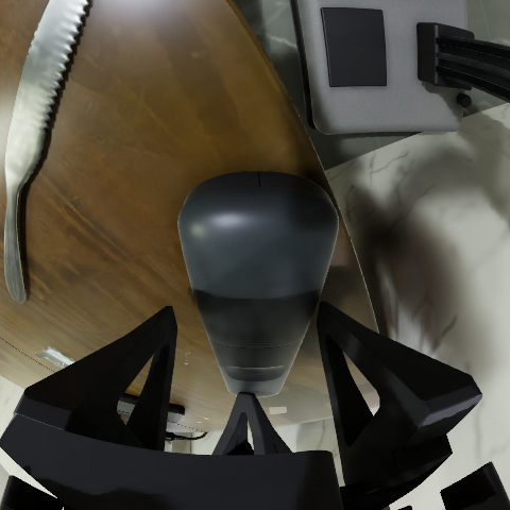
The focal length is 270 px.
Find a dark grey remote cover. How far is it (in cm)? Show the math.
Location: (239, 296)
Opposite edges: (185, 267), (329, 267)
Apparent size = 329 - 185 = 144 px
Actual size ≈ 4.9 cm
Distance from the camera = focal length * actual size / apparent size = 270 * 4.9 / 144 = 9.2 cm
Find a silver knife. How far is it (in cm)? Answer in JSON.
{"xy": [50, 68], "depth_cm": 5.3}
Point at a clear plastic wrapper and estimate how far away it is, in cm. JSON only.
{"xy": [61, 360], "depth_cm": 21.7}
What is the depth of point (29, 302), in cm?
14.5
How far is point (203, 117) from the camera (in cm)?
7.4
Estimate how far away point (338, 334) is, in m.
0.09
